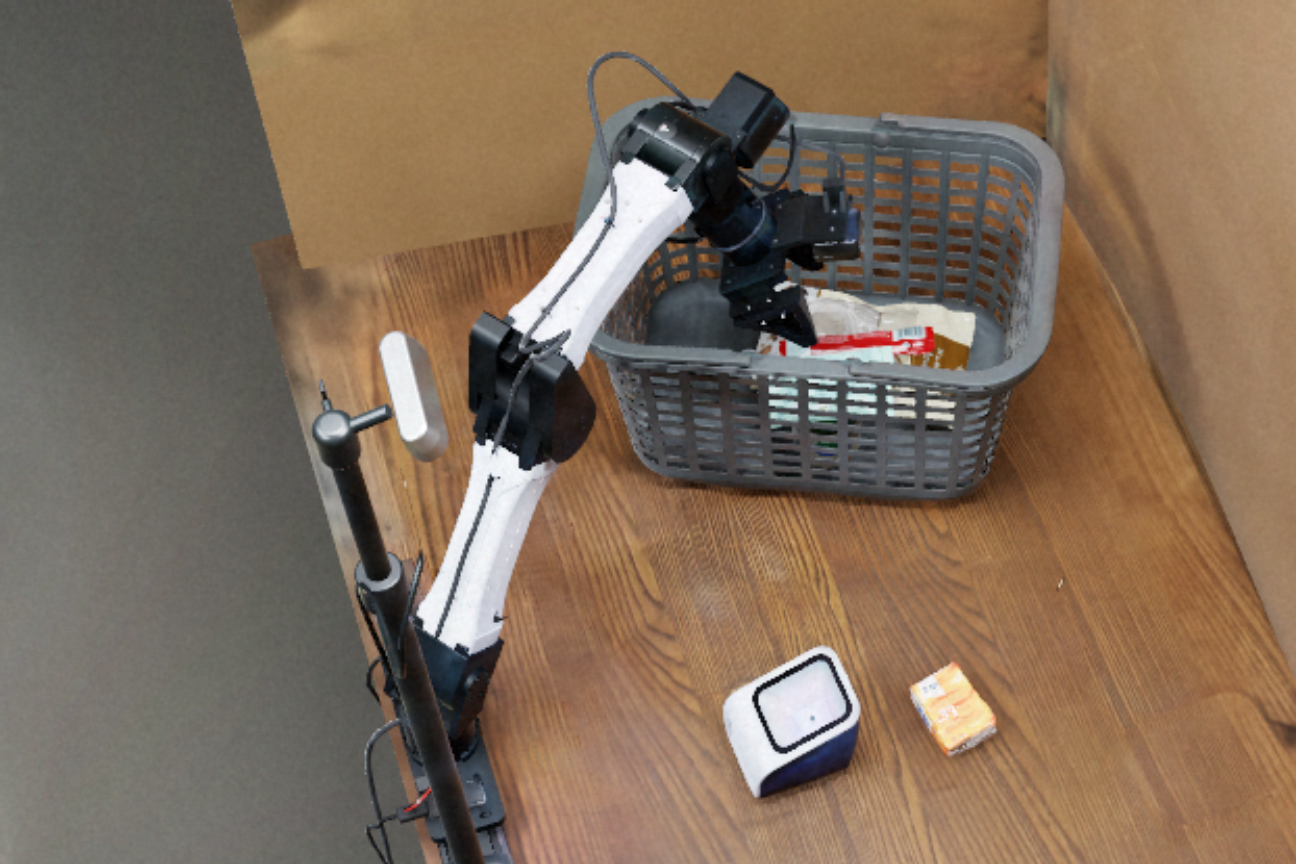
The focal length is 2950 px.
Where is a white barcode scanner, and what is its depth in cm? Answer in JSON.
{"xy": [817, 698], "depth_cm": 268.7}
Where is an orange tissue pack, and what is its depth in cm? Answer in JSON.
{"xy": [961, 702], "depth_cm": 270.6}
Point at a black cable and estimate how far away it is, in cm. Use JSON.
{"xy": [403, 633], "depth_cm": 179.8}
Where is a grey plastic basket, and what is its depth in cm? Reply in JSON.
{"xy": [905, 461], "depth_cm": 285.4}
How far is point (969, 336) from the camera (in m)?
2.906
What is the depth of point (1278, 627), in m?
2.756
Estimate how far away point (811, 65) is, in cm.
293.7
